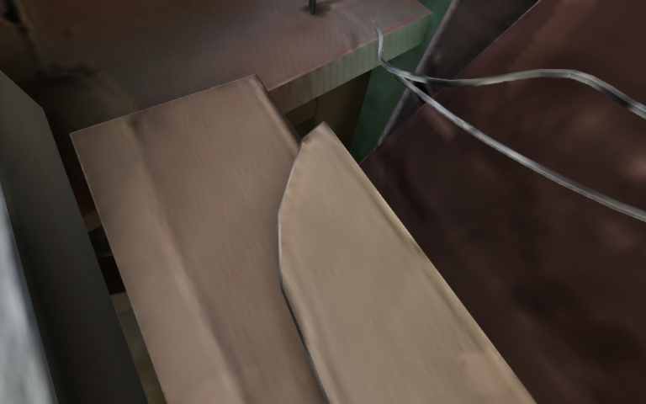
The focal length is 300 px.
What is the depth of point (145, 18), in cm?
13.8
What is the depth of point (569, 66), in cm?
8.2
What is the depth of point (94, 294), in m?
0.079
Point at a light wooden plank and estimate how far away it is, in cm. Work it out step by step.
Position in the image: (369, 264)
Opposite edges: (307, 354), (431, 261)
Size in pixels = √((431 - 307)² + (354 - 261)²) = 155 px
Physical size ≈ 3.8 cm
Depth = focal length · physical size / size in pixels = 300 · 3.8 / 155 = 7.4 cm
